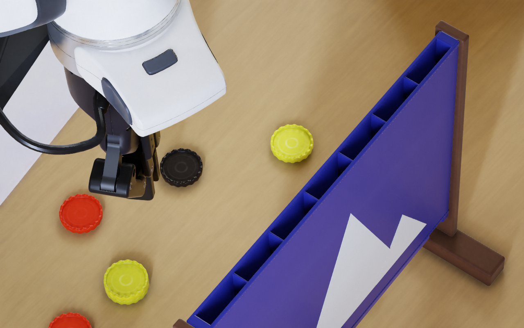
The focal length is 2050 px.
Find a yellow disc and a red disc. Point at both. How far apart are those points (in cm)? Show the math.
Yellow disc: at (293, 143), depth ~ 153.4 cm
Red disc: at (82, 214), depth ~ 150.7 cm
Difference across the image ~ 16.4 cm
Depth difference = 153.4 - 150.7 = 2.7 cm
Straight-line distance = sqrt(difference across the image**2 + depth difference**2) = sqrt(16.4**2 + 2.7**2) = 16.6 cm
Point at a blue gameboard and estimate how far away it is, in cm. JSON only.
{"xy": [406, 208], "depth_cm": 135.9}
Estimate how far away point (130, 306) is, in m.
1.466
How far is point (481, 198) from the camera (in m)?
1.504
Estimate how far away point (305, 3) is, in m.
1.614
